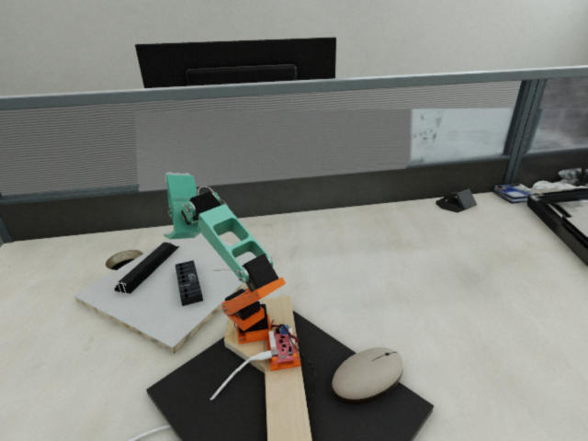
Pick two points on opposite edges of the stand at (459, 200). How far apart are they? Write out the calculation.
True size ≈ 10.1 cm
Edge pixels: (441, 208), (473, 195)
Apparent size = sqrt((473 - 441)^2 + (208 - 195)^2) = 35 px
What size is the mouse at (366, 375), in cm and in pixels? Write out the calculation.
True size ≈ 11.1 cm
Edge pixels: (332, 393), (402, 358)
Apparent size = sqrt((402 - 332)^2 + (393 - 358)^2) = 78 px
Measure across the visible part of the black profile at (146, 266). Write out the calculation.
True size ≈ 15.0 cm
Edge pixels: (119, 292), (170, 243)
Apparent size = sqrt((170 - 119)^2 + (292 - 243)^2) = 71 px
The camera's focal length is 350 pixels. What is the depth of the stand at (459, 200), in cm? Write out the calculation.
Distance from the camera = focal length * true size / apparent size = 350 * 10.1 / 35 = 101.0 cm
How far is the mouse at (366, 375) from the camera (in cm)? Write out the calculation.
Distance from the camera = focal length * true size / apparent size = 350 * 11.1 / 78 = 49.8 cm
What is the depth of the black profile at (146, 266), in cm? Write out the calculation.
Distance from the camera = focal length * true size / apparent size = 350 * 15.0 / 71 = 73.9 cm
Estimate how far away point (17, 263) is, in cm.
79.7
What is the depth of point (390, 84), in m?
0.856
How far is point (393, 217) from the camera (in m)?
0.939
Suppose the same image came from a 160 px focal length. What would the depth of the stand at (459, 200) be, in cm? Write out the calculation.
Distance from the camera = focal length * true size / apparent size = 160 * 10.1 / 35 = 46.2 cm
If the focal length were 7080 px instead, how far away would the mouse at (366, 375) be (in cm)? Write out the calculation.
Distance from the camera = focal length * true size / apparent size = 7080 * 11.1 / 78 = 1007.5 cm
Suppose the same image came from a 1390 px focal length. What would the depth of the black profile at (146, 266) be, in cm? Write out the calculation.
Distance from the camera = focal length * true size / apparent size = 1390 * 15.0 / 71 = 293.7 cm
